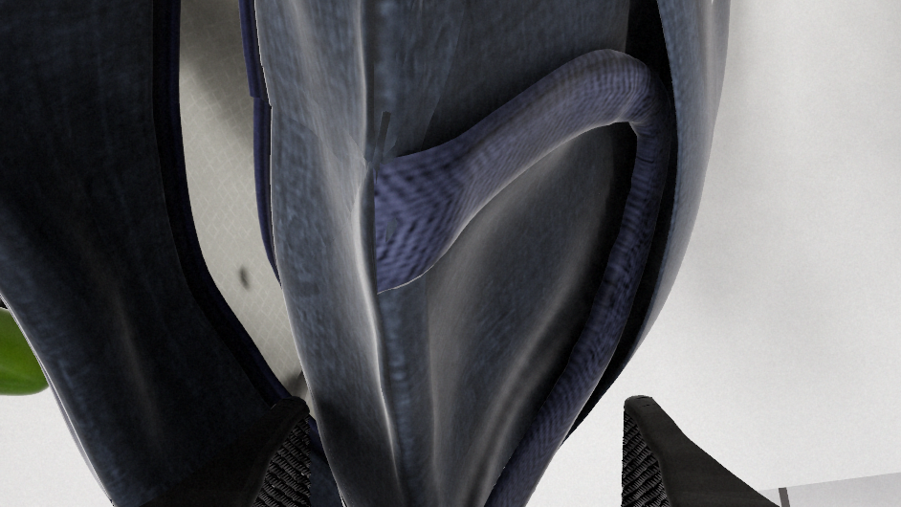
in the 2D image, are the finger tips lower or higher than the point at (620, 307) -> lower
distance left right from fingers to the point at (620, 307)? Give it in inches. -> 1.4 right
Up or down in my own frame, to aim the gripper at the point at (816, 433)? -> down
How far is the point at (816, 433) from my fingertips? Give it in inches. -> 12.0
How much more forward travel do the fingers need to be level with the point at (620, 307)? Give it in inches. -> 1.3
